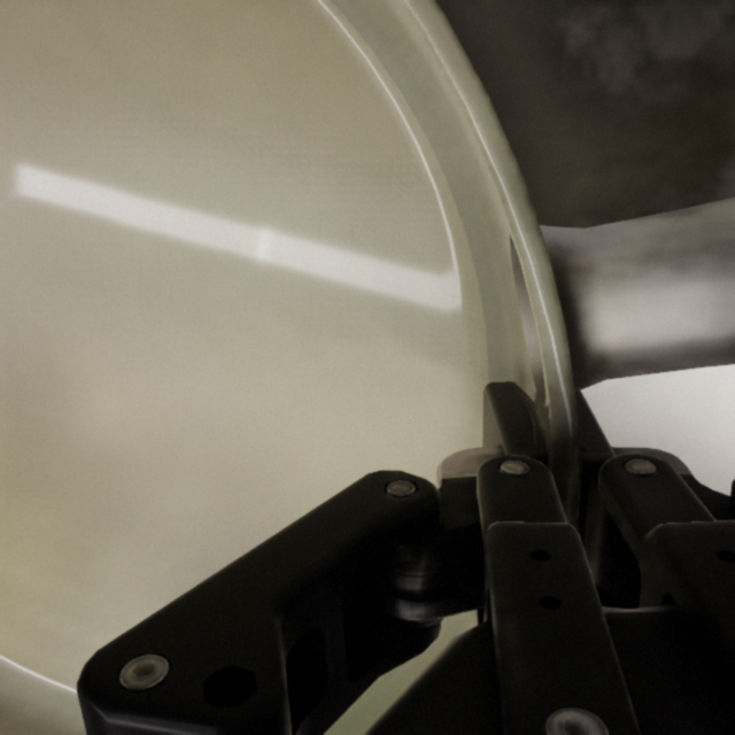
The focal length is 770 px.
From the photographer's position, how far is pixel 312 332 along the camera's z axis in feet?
0.623

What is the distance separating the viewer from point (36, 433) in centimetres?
22.8

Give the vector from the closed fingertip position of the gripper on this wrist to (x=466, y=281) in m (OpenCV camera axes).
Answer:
(-0.013, -0.031, 0.006)

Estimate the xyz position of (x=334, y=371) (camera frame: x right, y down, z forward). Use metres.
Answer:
(-0.008, 0.001, 0.192)

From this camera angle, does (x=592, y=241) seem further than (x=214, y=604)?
Yes

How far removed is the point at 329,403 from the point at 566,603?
117 millimetres

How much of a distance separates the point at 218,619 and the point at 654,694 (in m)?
0.049

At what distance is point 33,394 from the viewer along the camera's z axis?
0.223m

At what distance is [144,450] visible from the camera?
218mm

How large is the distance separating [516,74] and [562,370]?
10.1 centimetres

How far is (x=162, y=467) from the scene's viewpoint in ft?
0.717

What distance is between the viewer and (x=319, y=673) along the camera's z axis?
0.106 meters

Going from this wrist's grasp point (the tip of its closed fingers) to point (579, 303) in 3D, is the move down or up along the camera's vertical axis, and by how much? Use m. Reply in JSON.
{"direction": "up", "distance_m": 0.022}

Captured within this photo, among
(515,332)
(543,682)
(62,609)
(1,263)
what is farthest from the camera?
(62,609)

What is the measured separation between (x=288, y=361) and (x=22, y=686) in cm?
16.4

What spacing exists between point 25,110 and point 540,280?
14.2cm

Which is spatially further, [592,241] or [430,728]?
[592,241]

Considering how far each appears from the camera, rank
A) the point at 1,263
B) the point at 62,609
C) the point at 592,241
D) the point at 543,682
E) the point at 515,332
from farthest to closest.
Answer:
the point at 62,609, the point at 1,263, the point at 515,332, the point at 592,241, the point at 543,682

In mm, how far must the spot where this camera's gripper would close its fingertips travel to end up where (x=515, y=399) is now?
17

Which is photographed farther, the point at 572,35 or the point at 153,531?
the point at 153,531

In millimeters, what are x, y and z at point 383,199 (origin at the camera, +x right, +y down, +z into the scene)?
(3, -38, 173)

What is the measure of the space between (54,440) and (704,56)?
0.199 meters

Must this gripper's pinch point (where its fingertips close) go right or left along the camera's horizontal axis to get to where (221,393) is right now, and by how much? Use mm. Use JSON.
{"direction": "left", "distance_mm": 74}

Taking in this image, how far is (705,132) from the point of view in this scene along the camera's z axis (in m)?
0.185

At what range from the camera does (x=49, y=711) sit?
0.261 metres

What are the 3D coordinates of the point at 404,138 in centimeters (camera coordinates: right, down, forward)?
(0.8, -5.0, 16.7)

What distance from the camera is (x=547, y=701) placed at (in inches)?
2.82
